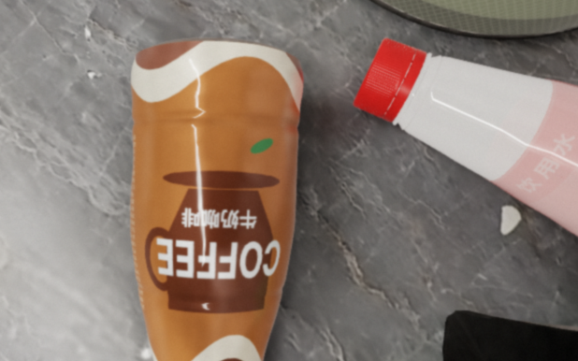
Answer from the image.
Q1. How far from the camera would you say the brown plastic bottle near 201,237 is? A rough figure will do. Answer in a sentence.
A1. From the viewpoint of this photo, the brown plastic bottle near 201,237 is 14 cm away.

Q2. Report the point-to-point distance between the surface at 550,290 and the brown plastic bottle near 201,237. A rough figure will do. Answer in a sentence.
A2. Going straight from the surface at 550,290 to the brown plastic bottle near 201,237 covers 16 cm.

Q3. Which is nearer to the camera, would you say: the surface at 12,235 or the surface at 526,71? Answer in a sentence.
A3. In this photo, of the surface at 12,235 and the surface at 526,71, the one closer to the camera is the surface at 12,235.

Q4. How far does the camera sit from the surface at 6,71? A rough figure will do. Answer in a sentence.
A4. From the lens, the surface at 6,71 is about 20 cm away.

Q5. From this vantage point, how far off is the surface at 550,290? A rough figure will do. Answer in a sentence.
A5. In this image, the depth of the surface at 550,290 is roughly 22 cm.

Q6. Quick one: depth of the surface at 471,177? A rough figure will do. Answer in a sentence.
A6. The surface at 471,177 appears at a camera distance of 22 cm.

